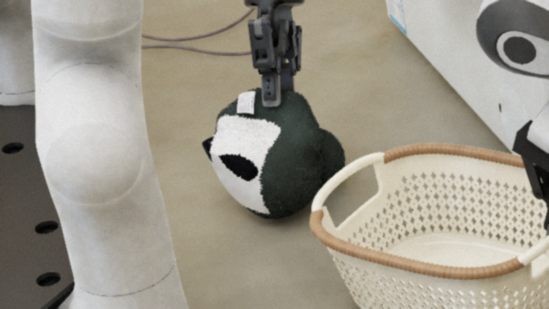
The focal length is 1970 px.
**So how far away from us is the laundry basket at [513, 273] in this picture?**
About 2.05 m

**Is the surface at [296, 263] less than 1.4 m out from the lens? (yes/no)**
No

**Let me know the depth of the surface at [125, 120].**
About 1.91 m

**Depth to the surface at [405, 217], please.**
About 2.31 m

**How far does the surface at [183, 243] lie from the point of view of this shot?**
About 2.40 m

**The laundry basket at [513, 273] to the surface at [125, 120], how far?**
About 0.44 m

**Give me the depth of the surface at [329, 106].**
About 2.64 m

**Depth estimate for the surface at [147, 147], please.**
About 1.96 m

